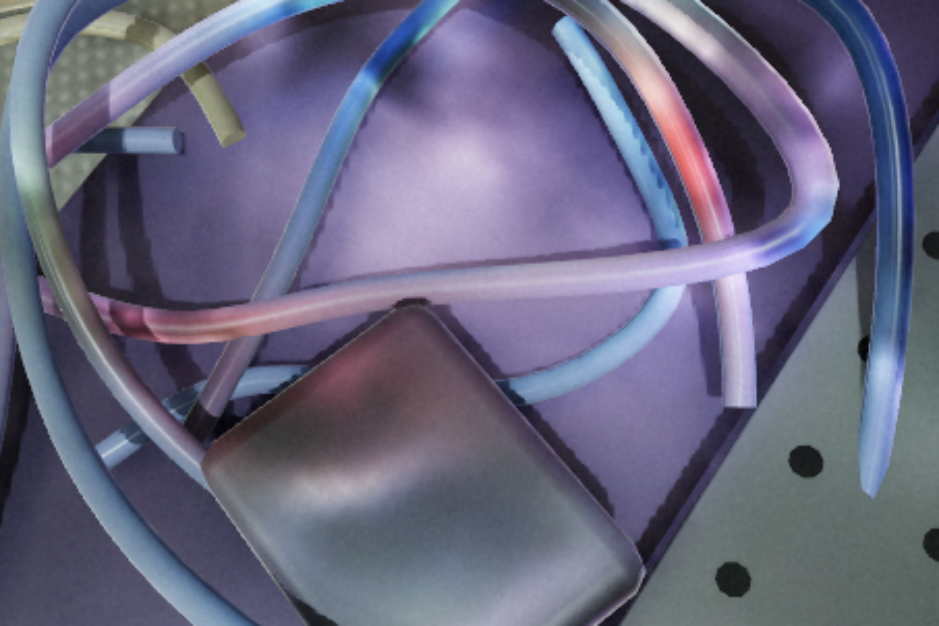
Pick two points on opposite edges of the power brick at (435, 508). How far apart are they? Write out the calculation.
Physical size ≈ 4.9 cm
Opposite edges: (300, 618), (534, 428)
Size in pixels = √((534 − 300)² + (618 − 428)²) = 301 px
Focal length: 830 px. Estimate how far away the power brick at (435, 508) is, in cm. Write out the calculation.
Distance from the camera = focal length × physical size / size in pixels = 830 × 4.9 / 301 = 13.5 cm
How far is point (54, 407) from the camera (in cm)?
14.6
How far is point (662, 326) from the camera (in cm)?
16.9
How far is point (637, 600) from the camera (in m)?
0.146
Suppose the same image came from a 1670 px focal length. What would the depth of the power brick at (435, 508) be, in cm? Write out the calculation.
Distance from the camera = focal length × physical size / size in pixels = 1670 × 4.9 / 301 = 27.2 cm
